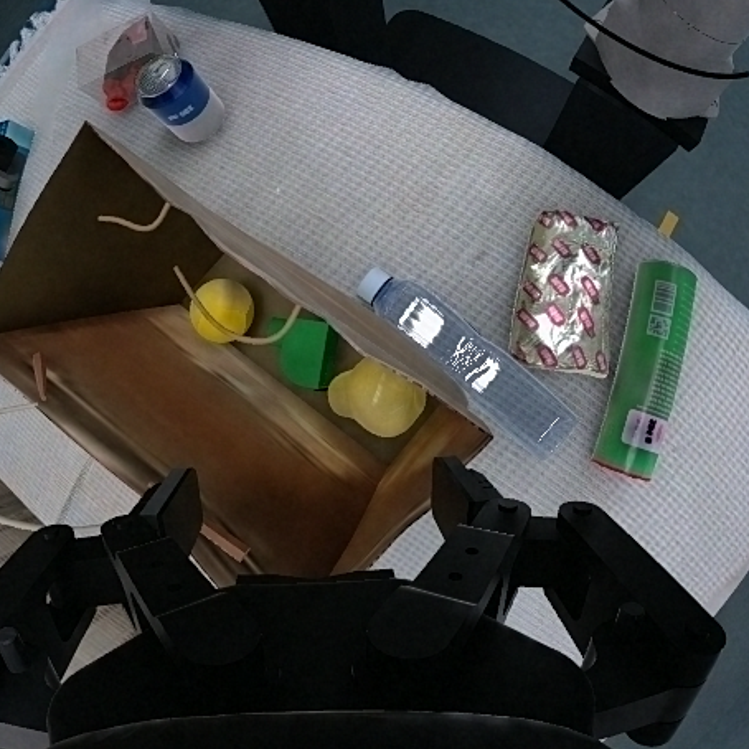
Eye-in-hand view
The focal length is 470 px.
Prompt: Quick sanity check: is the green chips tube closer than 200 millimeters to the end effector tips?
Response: No

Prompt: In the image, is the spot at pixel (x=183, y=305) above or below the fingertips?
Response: Above

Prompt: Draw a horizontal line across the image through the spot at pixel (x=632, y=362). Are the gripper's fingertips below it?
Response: Yes

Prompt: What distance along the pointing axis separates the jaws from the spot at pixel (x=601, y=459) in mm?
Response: 207

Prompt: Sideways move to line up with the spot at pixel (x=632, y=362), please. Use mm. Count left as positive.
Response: -291

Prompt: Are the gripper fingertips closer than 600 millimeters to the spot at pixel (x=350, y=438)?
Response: Yes

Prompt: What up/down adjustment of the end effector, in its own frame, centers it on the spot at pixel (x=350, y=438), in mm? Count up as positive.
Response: -82

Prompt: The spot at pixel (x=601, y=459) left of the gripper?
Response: No

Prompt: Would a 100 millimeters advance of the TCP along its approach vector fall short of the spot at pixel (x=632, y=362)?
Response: Yes

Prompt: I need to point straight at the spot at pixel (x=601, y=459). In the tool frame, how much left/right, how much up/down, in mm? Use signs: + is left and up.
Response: (-266, -76)

